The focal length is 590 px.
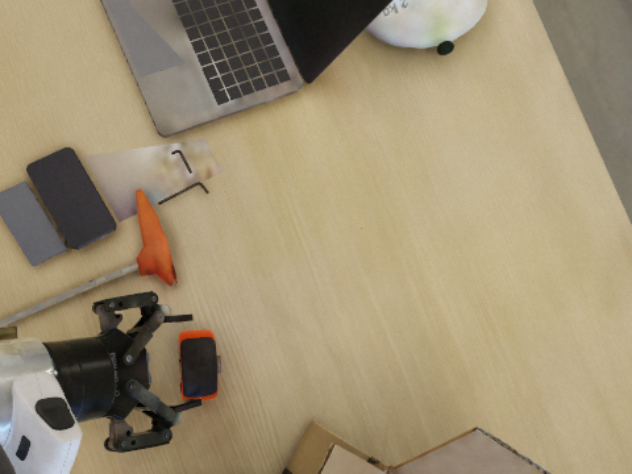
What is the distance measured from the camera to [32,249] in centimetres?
67.0

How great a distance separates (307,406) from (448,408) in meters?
0.190

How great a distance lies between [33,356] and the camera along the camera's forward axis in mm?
457

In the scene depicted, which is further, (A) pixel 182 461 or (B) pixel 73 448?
(A) pixel 182 461

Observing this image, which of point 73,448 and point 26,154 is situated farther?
point 26,154

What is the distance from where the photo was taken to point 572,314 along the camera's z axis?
33.32 inches

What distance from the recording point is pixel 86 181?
27.33 inches

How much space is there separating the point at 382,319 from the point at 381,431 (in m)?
0.141

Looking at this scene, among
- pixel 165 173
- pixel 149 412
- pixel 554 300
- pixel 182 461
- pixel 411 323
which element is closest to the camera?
pixel 149 412

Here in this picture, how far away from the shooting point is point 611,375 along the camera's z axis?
846 millimetres

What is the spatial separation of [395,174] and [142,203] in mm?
341

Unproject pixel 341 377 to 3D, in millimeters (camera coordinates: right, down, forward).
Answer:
(32, 178, 747)

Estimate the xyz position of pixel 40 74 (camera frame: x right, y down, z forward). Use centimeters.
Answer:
(-34.2, -20.1, 71.2)

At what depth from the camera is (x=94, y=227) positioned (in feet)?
2.252

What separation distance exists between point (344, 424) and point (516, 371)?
0.832 ft

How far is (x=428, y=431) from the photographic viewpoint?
764 millimetres

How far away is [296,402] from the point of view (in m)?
0.727
